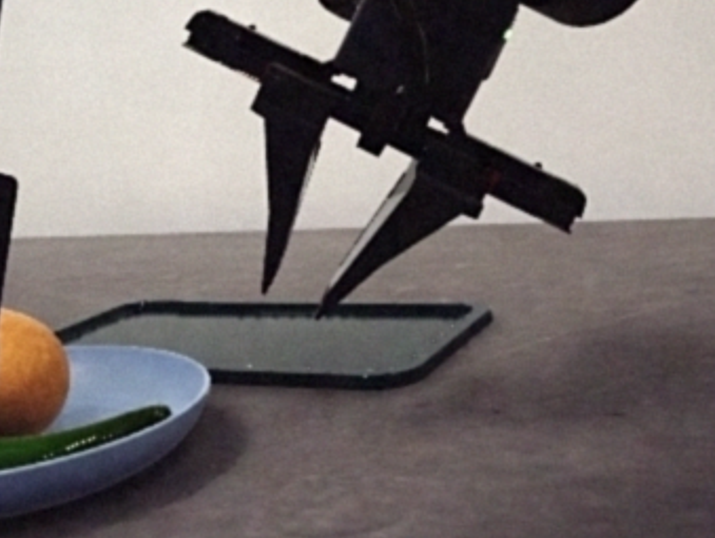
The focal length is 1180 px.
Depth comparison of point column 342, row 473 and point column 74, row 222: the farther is point column 74, row 222.
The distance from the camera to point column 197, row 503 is 45.3cm.
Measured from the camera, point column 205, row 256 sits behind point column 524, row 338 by 37.1cm.
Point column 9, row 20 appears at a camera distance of 122.4cm.
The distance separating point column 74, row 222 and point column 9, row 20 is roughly 23.0cm.
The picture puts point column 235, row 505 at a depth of 44.8cm.
